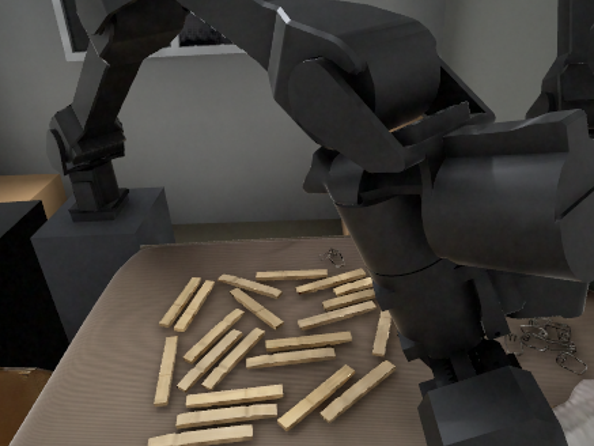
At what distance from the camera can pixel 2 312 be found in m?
1.24

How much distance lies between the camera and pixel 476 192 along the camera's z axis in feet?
0.67

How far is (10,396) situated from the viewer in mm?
626

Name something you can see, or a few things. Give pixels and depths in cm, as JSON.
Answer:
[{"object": "short wooden stick", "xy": [265, 390], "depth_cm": 38.4}, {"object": "pale peg", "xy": [320, 283], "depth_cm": 49.9}]

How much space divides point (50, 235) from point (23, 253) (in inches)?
32.37

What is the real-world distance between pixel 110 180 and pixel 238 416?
0.41 metres

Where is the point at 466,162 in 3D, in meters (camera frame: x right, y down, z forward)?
(0.074, -0.026, 0.215)

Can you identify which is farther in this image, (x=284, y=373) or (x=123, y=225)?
(x=123, y=225)

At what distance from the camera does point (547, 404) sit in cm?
24.0

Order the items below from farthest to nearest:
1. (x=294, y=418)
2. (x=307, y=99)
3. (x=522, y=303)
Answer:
(x=294, y=418), (x=522, y=303), (x=307, y=99)

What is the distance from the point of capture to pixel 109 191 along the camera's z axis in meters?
0.66

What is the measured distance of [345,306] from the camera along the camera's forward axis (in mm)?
473

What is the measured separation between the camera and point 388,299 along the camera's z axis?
276 mm

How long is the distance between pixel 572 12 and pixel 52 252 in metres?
0.70

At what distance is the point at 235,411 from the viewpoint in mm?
369

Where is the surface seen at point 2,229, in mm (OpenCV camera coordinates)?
(-772, 16, 1280)

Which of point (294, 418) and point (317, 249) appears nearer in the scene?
point (294, 418)

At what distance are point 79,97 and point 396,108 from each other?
41.9 centimetres
